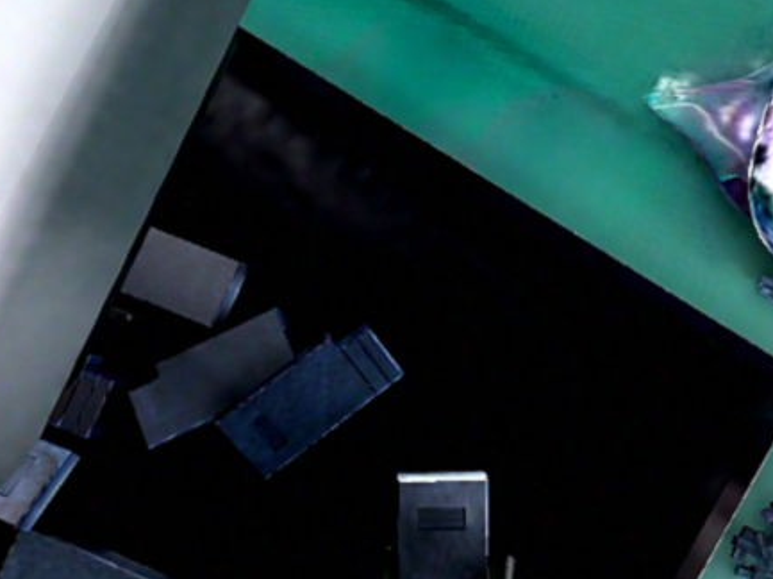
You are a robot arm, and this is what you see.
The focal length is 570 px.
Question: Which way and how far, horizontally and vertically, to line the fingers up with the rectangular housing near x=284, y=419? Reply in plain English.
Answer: For a straight-on approach to the rectangular housing near x=284, y=419, shift the end effector 0.037 m to the left and 0.020 m up.

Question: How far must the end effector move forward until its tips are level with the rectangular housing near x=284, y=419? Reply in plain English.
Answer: The approach-axis offset between the TCP and the rectangular housing near x=284, y=419 is 0.021 m.

